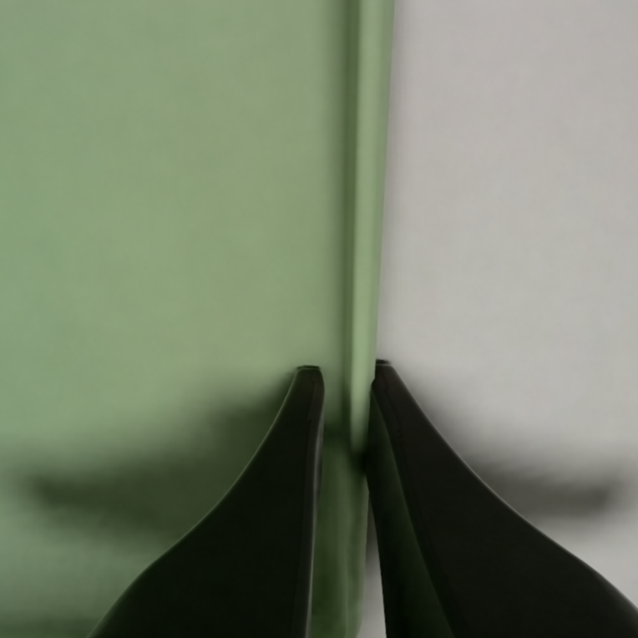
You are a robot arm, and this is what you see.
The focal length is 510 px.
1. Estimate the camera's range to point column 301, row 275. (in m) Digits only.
0.103
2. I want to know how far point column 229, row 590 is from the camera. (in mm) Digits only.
52
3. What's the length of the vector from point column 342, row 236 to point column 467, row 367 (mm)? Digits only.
43
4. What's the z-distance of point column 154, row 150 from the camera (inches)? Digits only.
3.7
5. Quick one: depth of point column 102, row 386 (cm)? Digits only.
12.0
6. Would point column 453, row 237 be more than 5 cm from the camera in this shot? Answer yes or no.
yes
